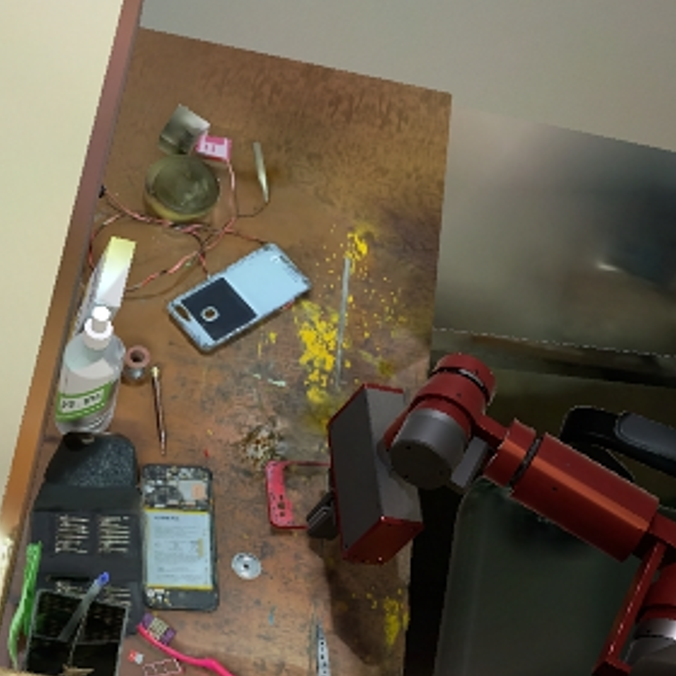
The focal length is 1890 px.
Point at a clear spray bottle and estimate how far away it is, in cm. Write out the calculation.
Location: (95, 377)
Opposite edges: (60, 379), (117, 389)
Span in the image = √((117 − 60)² + (389 − 379)²) = 58 px
Real span ≈ 5.7 cm
Depth = focal length × real span / span in the image = 1890 × 5.7 / 58 = 185.7 cm
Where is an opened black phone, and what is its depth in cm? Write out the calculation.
Location: (165, 515)
Opposite edges: (142, 539), (214, 537)
Span in the image = √((214 − 142)² + (539 − 537)²) = 72 px
Real span ≈ 7.2 cm
Depth = focal length × real span / span in the image = 1890 × 7.2 / 72 = 189.0 cm
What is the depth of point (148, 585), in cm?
182.3
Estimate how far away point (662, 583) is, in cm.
158.1
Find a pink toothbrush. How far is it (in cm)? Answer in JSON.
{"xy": [148, 636], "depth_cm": 179.1}
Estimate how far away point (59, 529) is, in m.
1.845
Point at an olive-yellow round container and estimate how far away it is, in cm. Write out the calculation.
Location: (177, 201)
Opposite edges: (145, 188), (219, 188)
Span in the image = 219 − 145 = 74 px
Real span ≈ 8.1 cm
Depth = focal length × real span / span in the image = 1890 × 8.1 / 74 = 206.9 cm
